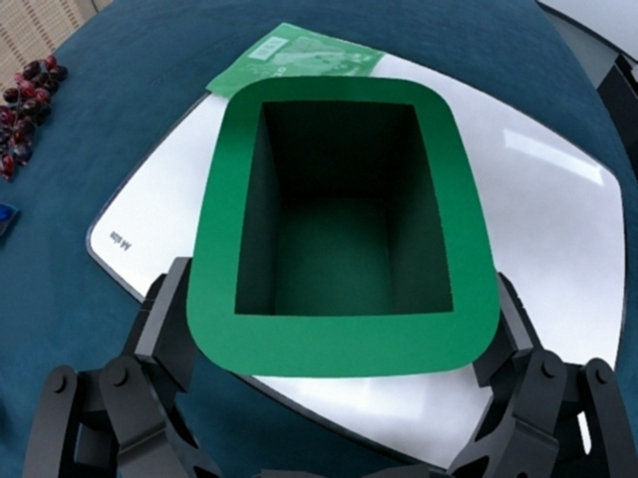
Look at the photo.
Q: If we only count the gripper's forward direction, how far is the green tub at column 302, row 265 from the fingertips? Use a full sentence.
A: Moving straight along its axis, the tool tip reaches the level of the green tub after 1.3 cm.
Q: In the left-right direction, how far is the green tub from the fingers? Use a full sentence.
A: Laterally, the green tub lies away from the gripper tips by 1.1 cm left.
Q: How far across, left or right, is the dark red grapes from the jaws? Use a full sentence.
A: Lining my fingers up with the dark red grapes takes a sideways move of 27.6 cm left.
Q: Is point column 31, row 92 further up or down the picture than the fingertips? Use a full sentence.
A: In the picture, point column 31, row 92 appears further up.
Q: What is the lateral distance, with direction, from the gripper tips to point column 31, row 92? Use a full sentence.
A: The side-to-side move that centers the gripper on point column 31, row 92 is 27.3 cm left.
